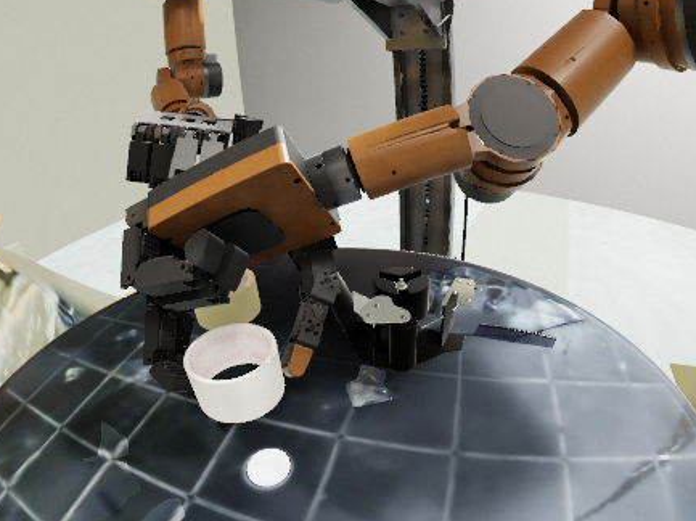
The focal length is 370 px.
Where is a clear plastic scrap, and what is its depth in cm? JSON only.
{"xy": [372, 378], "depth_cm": 36.2}
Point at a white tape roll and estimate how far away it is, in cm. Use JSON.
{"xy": [253, 344], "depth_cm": 35.2}
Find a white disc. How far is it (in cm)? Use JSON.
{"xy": [266, 463], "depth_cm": 28.6}
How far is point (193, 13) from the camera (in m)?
0.673
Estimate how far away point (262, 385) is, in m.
0.292
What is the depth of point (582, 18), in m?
0.240
